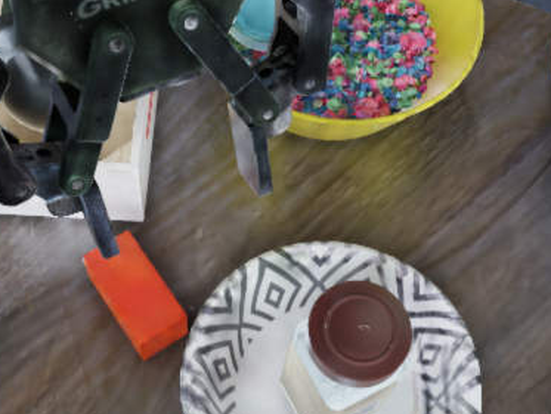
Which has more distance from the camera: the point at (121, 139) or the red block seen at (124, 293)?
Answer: the point at (121, 139)
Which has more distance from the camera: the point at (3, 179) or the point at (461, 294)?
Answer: the point at (461, 294)
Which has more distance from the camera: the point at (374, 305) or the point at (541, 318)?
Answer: the point at (541, 318)
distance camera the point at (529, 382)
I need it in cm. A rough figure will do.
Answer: about 46 cm
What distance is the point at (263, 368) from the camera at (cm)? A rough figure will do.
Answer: about 45 cm
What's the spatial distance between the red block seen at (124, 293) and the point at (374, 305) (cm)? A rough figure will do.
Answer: about 15 cm
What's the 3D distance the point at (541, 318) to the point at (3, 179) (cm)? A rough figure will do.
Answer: about 32 cm
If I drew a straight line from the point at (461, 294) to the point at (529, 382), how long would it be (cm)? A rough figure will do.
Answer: about 6 cm
